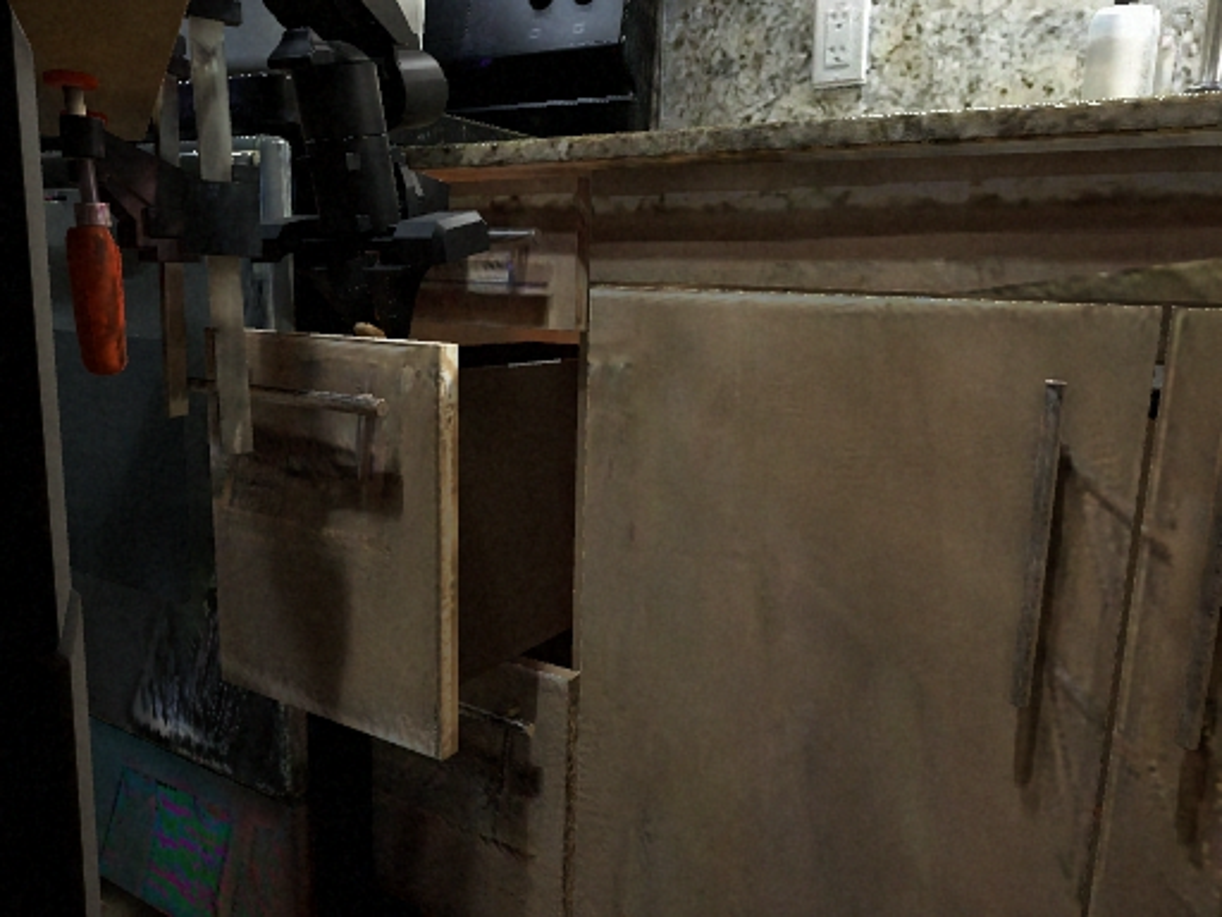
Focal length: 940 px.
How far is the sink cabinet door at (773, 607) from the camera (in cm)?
69.2
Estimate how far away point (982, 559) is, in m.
0.613
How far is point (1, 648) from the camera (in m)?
0.308
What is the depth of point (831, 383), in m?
0.651
